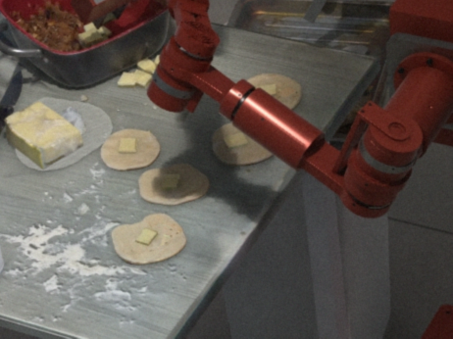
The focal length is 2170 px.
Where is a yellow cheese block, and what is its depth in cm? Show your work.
Location: (65, 128)
Edges: (15, 153), (99, 108)
Span in pixels = sqrt((99 - 15)^2 + (153 - 108)^2) = 95 px
Real span: about 15.9 cm
Depth = focal length * real span / span in pixels = 2170 * 15.9 / 95 = 363.2 cm
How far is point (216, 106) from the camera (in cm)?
344.2
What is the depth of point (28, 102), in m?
3.516
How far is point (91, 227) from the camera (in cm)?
324.5
